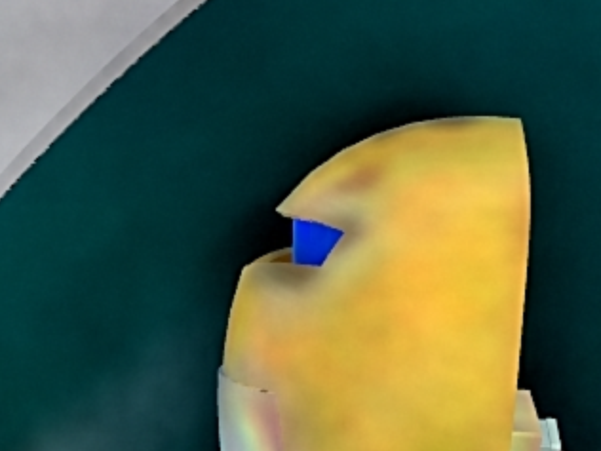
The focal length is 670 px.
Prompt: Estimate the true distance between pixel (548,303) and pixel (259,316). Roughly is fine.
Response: 4 cm

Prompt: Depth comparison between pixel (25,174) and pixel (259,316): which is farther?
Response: pixel (25,174)

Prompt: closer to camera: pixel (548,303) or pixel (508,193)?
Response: pixel (508,193)

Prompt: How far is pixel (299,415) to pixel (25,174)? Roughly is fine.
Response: 6 cm

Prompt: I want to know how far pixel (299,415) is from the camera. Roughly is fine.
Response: 7 cm

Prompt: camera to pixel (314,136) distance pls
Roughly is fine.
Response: 9 cm

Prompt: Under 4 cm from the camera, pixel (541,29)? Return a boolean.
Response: false

